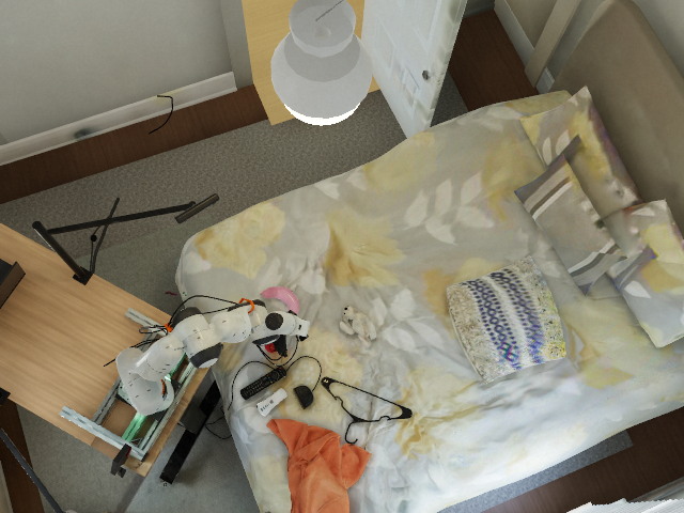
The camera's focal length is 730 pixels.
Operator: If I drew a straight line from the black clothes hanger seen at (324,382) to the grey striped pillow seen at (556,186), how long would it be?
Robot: 4.5 ft
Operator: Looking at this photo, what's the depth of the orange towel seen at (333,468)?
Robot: 9.7 ft
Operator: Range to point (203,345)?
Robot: 8.0 ft
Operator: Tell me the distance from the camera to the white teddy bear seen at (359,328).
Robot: 10.5 ft
